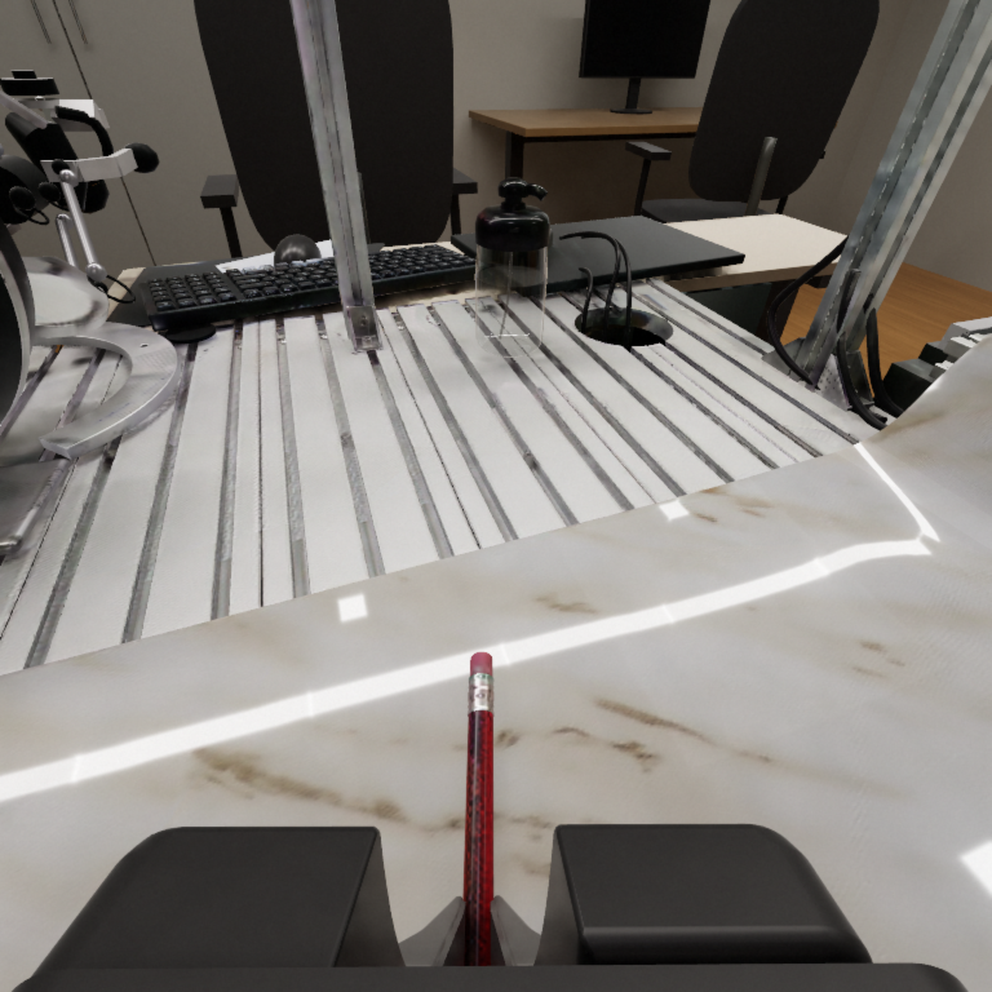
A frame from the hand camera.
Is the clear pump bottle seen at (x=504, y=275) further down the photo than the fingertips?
no
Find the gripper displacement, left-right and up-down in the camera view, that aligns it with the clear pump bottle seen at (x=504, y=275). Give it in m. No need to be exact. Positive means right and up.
[0.02, 0.21]
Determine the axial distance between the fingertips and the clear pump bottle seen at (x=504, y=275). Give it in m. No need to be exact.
0.37
